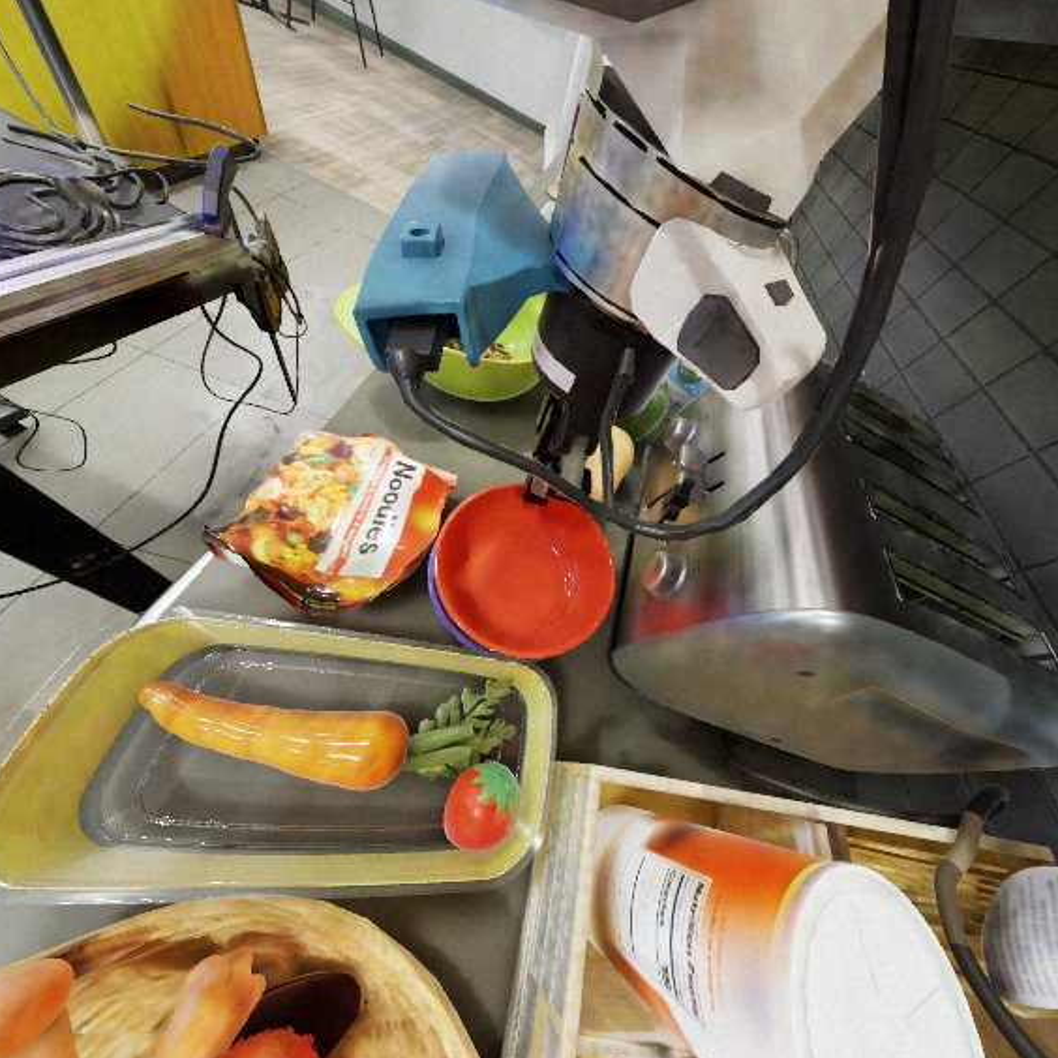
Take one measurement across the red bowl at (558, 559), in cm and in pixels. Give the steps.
Physical size: about 13.9 cm
Edges: (437, 540), (610, 605)
Size in the image = sqrt((610 - 437)^2 + (605 - 540)^2) = 185 px
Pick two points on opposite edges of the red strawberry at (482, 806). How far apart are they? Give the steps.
Physical size: about 4.4 cm
Edges: (450, 790), (515, 823)
Size in the image = sqrt((515 - 450)^2 + (823 - 790)^2) = 73 px
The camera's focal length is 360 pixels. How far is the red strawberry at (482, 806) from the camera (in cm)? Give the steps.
Depth = focal length * physical size / size in the image = 360 * 4.4 / 73 = 21.7 cm
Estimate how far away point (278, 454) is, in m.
1.162
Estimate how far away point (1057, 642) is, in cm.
27.6
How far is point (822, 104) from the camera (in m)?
0.100
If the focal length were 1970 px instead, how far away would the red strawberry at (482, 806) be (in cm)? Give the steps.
Depth = focal length * physical size / size in the image = 1970 * 4.4 / 73 = 118.7 cm
